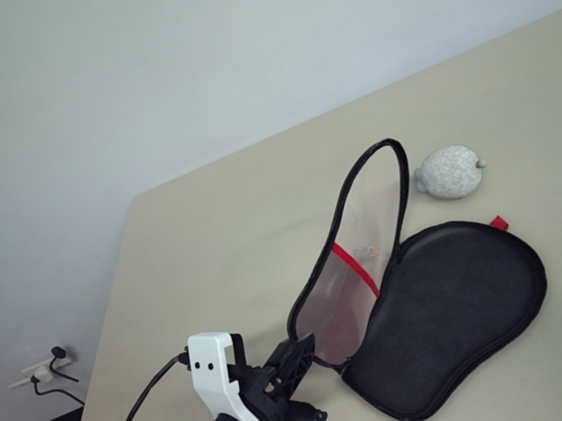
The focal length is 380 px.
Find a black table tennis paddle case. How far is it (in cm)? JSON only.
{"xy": [410, 319], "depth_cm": 46.6}
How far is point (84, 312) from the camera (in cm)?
116.8
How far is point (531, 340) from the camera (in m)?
0.403
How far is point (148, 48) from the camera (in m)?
0.803
